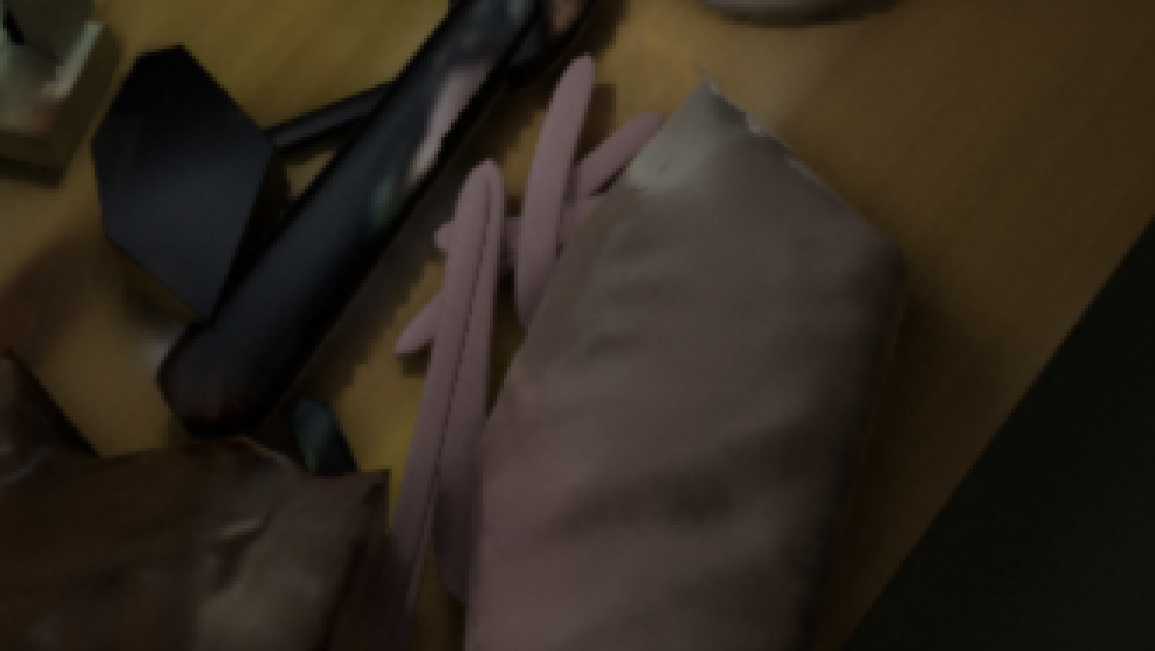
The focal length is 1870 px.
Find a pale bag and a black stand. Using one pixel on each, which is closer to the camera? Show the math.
Pale bag: at (628, 411), depth ≈ 79.4 cm
Black stand: at (187, 229), depth ≈ 91.4 cm
Compare the depths: 79.4 < 91.4
Closer to the camera: pale bag
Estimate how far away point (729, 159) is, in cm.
84.9
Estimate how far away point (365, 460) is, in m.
0.883
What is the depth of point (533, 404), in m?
0.817
